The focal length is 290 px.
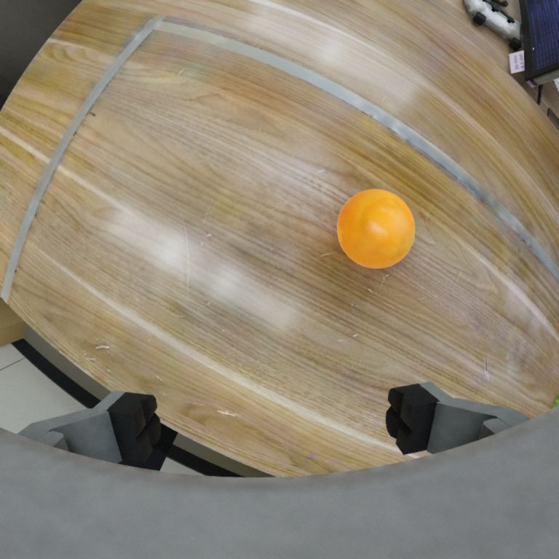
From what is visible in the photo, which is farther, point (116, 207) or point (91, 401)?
point (91, 401)

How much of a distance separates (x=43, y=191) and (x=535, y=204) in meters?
0.712

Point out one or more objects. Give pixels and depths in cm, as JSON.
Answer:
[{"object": "orange ball", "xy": [373, 244], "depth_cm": 23.8}]

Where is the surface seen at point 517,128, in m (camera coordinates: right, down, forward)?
(0.372, -0.236, 0.301)

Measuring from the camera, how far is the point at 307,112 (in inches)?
11.50

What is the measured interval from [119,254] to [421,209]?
35.6cm

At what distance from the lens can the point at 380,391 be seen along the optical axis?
32.5 centimetres

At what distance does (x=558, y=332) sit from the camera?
0.335 meters

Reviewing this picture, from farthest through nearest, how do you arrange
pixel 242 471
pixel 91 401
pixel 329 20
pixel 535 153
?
pixel 242 471
pixel 91 401
pixel 535 153
pixel 329 20

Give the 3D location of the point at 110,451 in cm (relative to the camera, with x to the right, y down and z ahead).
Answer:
(-5.0, 5.1, 6.5)

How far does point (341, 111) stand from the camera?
29.3cm

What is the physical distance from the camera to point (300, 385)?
32.0 cm

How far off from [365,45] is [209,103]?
0.222 m

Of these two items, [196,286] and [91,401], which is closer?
[196,286]

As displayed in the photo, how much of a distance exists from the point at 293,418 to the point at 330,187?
0.272 m

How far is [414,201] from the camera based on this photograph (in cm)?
30.6

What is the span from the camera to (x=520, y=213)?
31.3 cm

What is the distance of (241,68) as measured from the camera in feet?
0.930
